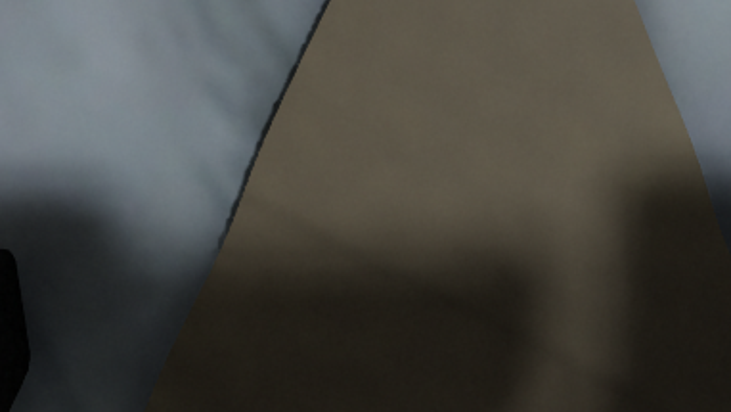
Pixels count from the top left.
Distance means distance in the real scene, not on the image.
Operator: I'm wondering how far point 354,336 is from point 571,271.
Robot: 2.5 cm
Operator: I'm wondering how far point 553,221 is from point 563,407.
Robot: 2.2 cm
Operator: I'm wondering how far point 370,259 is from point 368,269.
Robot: 0.1 cm
